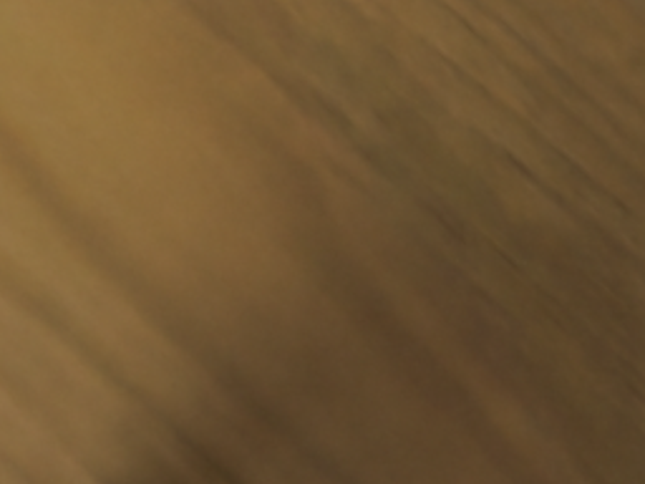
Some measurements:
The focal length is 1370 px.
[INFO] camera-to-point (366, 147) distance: 20.1cm.
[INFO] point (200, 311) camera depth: 19.6cm.
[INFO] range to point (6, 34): 19.7cm.
